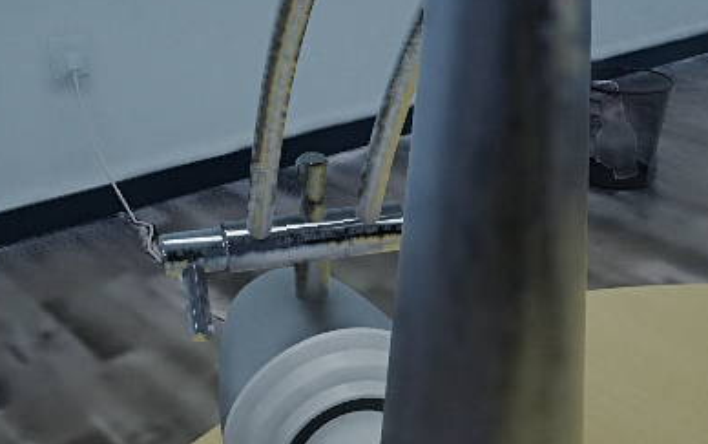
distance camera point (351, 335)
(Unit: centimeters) roughly 24.3 cm
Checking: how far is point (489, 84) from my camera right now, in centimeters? roughly 11.7 cm
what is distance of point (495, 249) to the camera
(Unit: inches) roughly 4.9 in
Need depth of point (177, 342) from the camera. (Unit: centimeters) roughly 187.8 cm
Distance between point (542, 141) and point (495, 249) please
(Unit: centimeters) roughly 1.4 cm
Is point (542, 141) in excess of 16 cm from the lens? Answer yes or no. no
